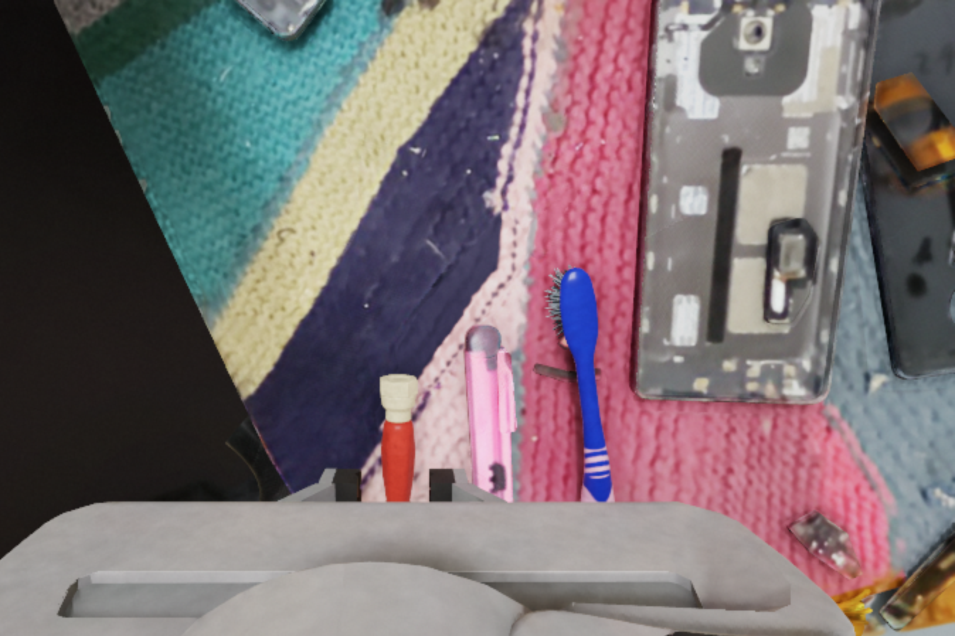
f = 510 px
tool-frame move to the point at [893, 370]: 0.21 meters to the right / 0.05 meters up / 0.01 meters forward
finger alignment to the point at [867, 119]: 0.18 meters to the right / 0.14 meters up
the point at [944, 211] in-plane end effector correction: 0.22 meters to the right / 0.11 meters up
